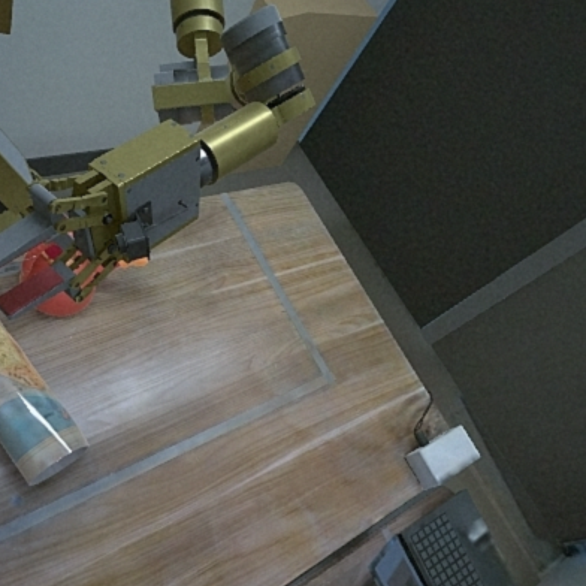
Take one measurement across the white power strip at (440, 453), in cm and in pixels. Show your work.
True span ≈ 7.5 cm
Opposite edges: (432, 440), (453, 475)
Apparent span = √((453 - 432)² + (475 - 440)²) = 41 px
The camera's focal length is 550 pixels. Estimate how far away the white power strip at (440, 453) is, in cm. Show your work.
Depth = focal length × true span / apparent span = 550 × 7.5 / 41 = 100.6 cm
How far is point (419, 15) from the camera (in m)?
2.085
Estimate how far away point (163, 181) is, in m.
0.478
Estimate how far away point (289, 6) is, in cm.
182.5
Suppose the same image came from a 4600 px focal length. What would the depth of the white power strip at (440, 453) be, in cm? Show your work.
Depth = focal length × true span / apparent span = 4600 × 7.5 / 41 = 841.5 cm
